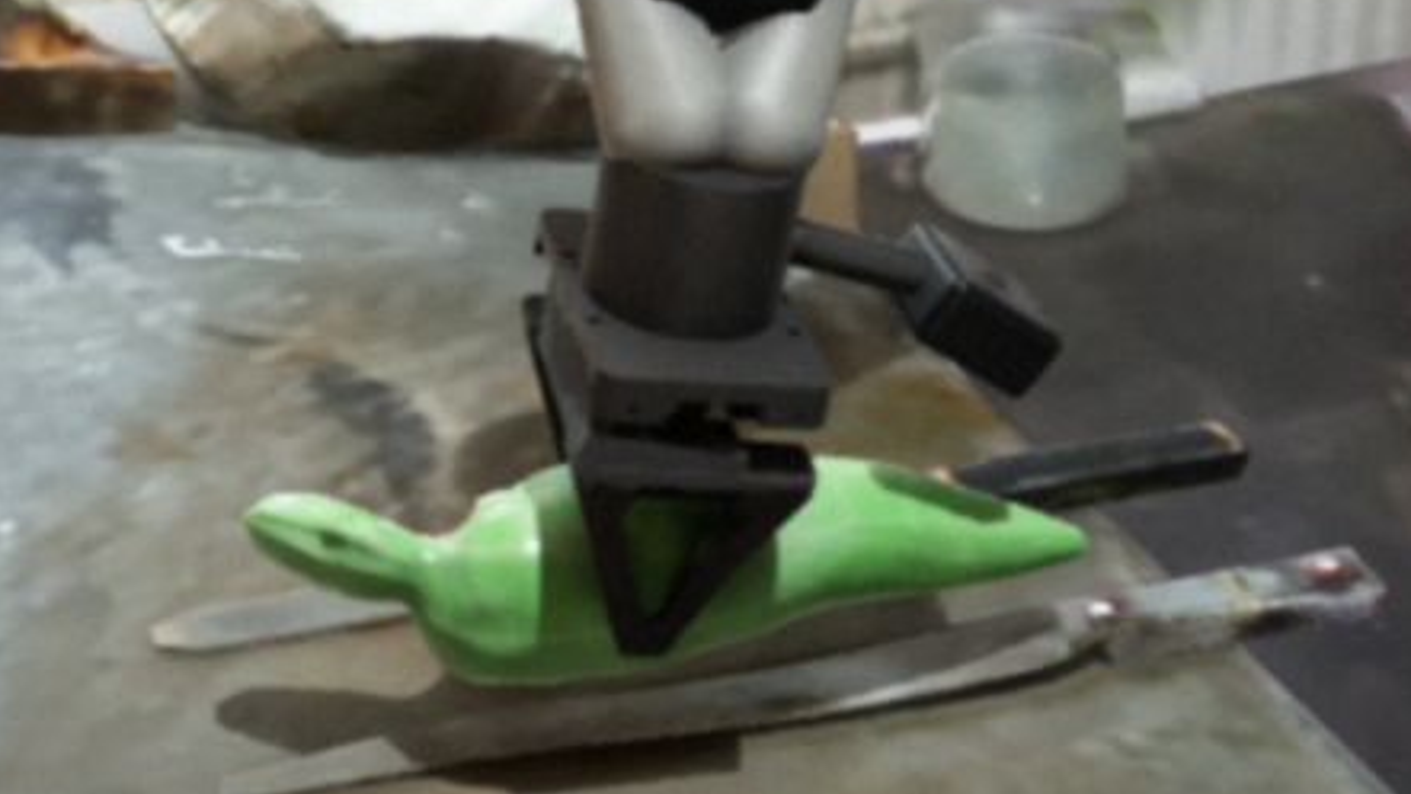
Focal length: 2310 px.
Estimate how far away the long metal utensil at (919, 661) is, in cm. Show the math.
Physical size ≈ 37.0 cm
Opposite edges: (217, 789), (1375, 578)
Apparent size = √((1375 - 217)² + (789 - 578)²) = 1177 px
Depth = focal length × physical size / apparent size = 2310 × 37.0 / 1177 = 72.6 cm
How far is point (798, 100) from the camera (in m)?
0.62
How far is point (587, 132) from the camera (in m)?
1.12
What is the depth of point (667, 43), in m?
0.61
